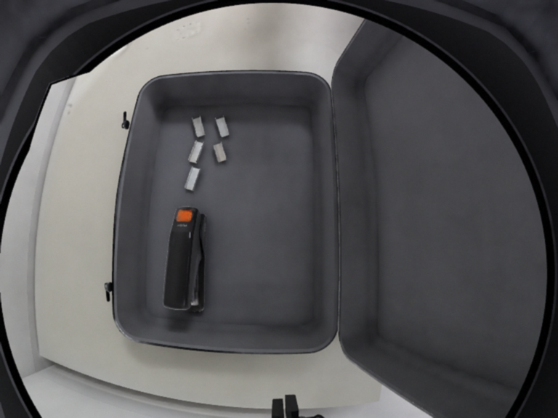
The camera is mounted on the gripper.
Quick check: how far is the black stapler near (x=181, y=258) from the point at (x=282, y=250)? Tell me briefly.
My estimate is 0.133 m.
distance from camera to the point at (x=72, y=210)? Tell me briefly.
Around 0.350 m.
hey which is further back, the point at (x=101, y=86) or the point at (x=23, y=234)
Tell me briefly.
Farther: the point at (x=101, y=86)
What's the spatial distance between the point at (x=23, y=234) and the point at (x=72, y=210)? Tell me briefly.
I'd say 0.110 m.
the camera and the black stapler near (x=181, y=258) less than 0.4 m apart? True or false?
True
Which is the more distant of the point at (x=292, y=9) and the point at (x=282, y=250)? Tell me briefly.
I'd go with the point at (x=292, y=9).
